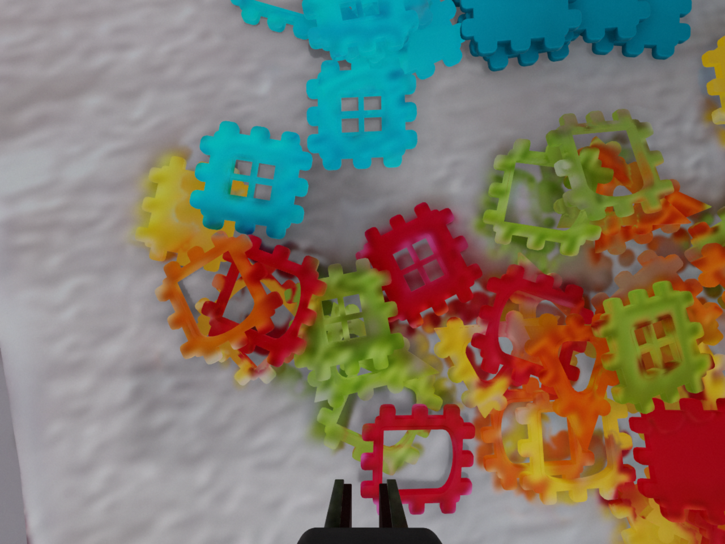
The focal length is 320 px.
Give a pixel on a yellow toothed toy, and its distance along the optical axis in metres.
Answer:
(489,394), 0.153 metres

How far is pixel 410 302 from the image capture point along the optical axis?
0.159 meters

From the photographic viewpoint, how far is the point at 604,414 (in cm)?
14.7

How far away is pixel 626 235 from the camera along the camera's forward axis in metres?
0.160

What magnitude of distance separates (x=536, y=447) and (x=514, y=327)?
0.190ft

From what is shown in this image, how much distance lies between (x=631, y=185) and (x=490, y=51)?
9.5cm

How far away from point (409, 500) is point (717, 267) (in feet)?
0.617

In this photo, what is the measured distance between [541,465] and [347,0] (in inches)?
9.64

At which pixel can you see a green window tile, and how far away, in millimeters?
[662,307], 148 millimeters

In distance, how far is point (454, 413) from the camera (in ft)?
0.500

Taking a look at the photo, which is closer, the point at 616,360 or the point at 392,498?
the point at 392,498

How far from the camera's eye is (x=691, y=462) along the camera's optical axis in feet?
0.476

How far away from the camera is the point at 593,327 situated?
0.478 ft

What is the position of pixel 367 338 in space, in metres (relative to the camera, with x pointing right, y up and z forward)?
(0.003, -0.031, 0.151)

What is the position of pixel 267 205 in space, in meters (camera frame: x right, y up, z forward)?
(-0.047, 0.033, 0.158)

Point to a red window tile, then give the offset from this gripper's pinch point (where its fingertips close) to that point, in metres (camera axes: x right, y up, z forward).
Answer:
(436, 229), offset (0.036, 0.114, 0.039)

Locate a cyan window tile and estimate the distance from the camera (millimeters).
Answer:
(279,220), 158 millimeters

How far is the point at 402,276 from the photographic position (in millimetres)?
159

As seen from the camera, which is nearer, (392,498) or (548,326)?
(392,498)

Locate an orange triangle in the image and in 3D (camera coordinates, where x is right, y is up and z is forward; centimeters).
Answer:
(546, 344), at (8.5, -3.3, 14.7)

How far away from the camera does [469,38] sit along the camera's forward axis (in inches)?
6.21
